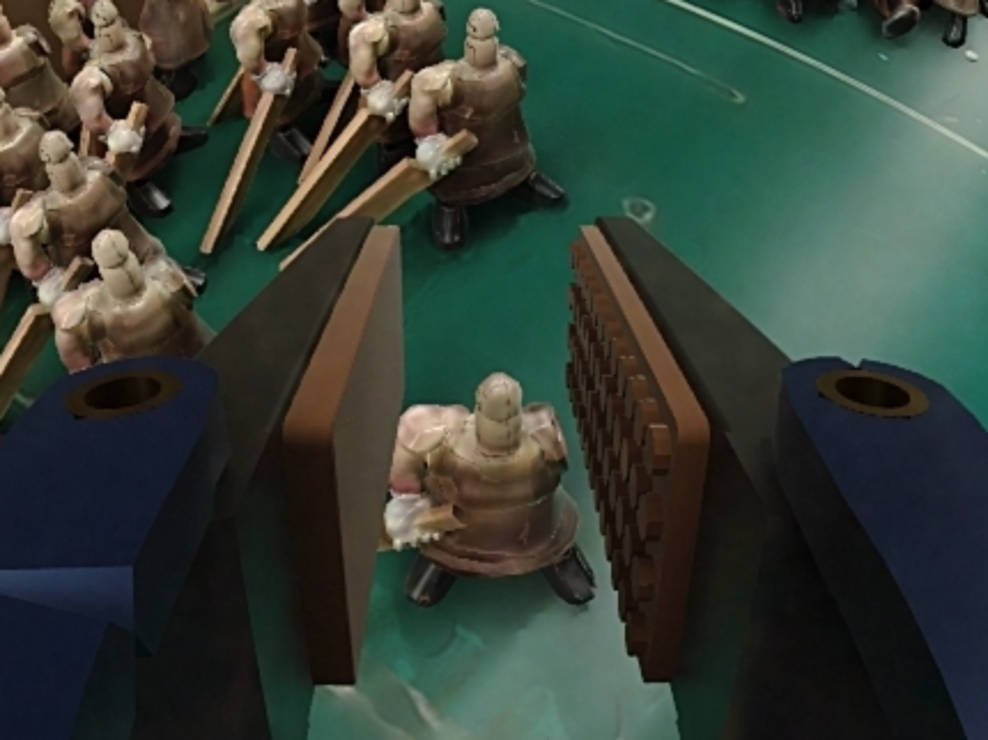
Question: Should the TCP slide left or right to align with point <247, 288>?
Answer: Aligning the TCP with point <247, 288> requires a shift to the left.

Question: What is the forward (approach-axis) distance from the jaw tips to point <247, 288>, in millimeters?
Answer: Along the gripper's pointing direction, point <247, 288> lies ahead of the fingertips by 117 millimeters.

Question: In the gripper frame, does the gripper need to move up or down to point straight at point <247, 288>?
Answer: In the gripper's own frame, the vertical direction toward point <247, 288> is down.

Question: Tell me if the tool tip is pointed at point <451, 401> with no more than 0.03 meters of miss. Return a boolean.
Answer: False

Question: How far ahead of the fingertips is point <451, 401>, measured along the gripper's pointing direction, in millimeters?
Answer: Along the gripper's pointing direction, point <451, 401> lies ahead of the fingertips by 87 millimeters.

